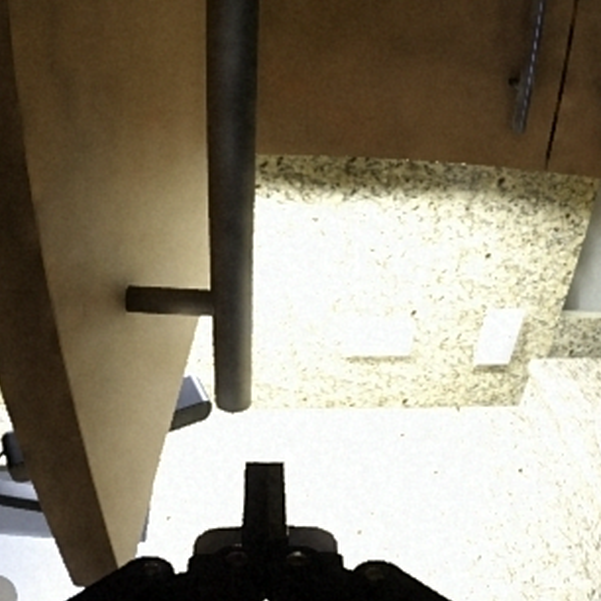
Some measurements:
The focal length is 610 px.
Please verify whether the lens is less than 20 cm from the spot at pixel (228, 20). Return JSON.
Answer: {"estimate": true}
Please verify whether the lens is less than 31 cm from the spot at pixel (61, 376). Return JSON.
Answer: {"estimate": true}
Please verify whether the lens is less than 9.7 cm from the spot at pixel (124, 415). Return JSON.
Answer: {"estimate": false}
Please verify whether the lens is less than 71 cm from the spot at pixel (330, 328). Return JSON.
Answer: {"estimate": false}
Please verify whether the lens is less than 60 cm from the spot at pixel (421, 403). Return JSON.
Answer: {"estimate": false}
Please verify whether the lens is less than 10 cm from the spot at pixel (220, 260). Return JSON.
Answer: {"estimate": false}
